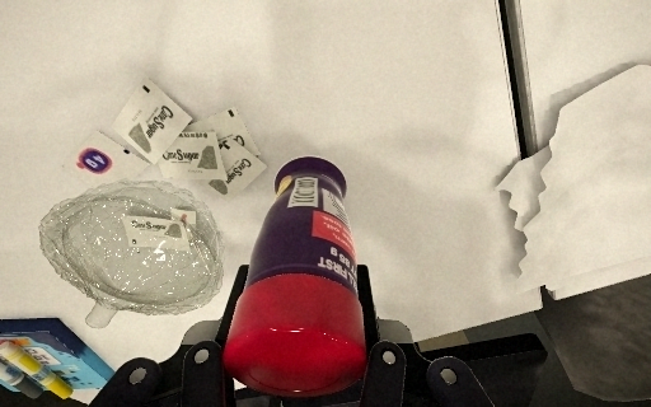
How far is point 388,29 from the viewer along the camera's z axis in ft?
0.582

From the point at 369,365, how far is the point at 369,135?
165 mm

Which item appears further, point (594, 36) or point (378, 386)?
point (594, 36)

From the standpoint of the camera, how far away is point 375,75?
0.193 metres

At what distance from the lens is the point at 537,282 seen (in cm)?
29.4

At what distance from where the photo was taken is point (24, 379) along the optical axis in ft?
1.306

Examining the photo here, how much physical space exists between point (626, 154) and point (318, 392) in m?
0.285

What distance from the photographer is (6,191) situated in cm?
24.5

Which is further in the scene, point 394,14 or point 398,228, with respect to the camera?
point 398,228

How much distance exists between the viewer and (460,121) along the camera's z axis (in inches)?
8.35

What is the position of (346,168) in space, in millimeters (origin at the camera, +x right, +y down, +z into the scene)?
(17, -29, 235)

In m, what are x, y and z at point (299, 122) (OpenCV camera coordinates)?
(-0.020, -0.061, 0.212)

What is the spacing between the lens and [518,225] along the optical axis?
255 millimetres

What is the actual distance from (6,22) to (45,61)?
0.024 m

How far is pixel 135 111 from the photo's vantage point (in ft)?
0.666

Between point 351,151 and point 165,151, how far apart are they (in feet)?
0.478
